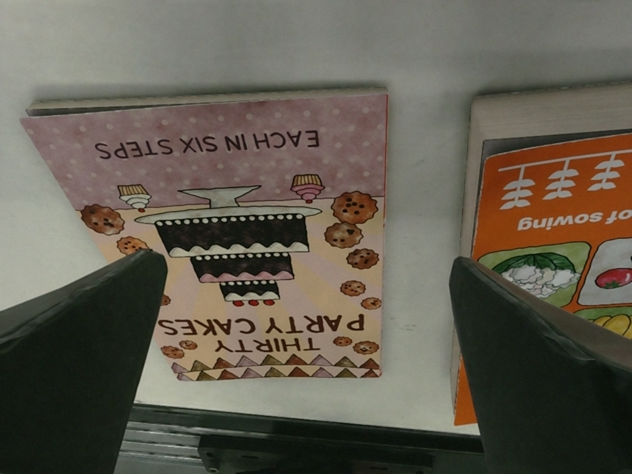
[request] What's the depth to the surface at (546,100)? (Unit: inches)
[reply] approximately 6 in
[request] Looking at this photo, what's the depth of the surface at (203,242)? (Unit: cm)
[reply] approximately 22 cm
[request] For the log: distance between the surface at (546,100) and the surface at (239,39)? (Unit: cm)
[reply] approximately 10 cm
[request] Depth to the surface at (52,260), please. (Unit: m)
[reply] approximately 0.25 m
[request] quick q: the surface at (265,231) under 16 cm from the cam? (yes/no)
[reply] no
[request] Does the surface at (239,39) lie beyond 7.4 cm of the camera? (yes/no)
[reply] yes
